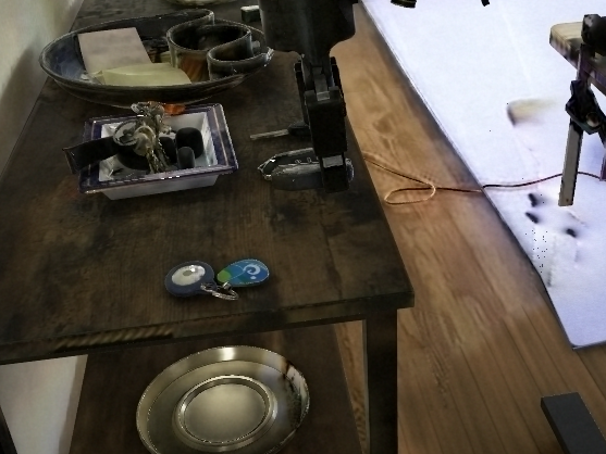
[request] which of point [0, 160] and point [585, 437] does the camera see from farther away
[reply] Point [585, 437], it's more distant.
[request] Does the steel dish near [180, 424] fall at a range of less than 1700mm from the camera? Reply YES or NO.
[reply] YES.
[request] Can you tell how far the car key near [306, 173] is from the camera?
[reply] Looks like 681mm.
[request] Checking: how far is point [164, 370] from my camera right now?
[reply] The depth is 1016mm.
